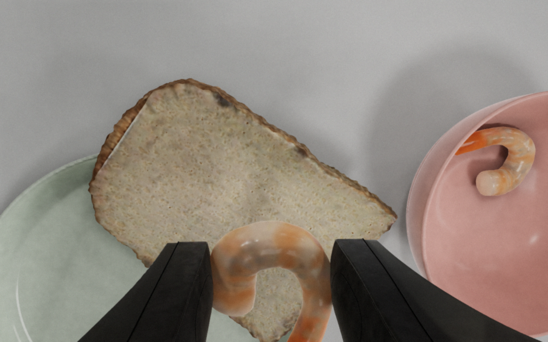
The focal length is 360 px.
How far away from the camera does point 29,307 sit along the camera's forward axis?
208mm

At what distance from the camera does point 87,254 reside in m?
0.207

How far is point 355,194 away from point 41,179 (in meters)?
0.155

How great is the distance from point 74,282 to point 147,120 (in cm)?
11.4

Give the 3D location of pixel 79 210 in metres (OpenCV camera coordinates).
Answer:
(-0.109, 0.022, 0.202)

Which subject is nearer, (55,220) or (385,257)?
(385,257)

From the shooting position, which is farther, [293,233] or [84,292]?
[84,292]

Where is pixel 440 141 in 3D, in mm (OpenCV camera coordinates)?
(85, -15, 186)

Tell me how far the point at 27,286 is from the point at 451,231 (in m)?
0.257

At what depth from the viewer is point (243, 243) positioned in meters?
0.109

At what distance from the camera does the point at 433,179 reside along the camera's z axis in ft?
0.554

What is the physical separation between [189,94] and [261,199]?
0.061 metres

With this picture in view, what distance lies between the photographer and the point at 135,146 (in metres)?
0.168

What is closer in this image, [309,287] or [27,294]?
[309,287]

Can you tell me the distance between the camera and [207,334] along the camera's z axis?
227 mm

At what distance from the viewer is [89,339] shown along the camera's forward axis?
69 mm

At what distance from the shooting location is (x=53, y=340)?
0.703ft
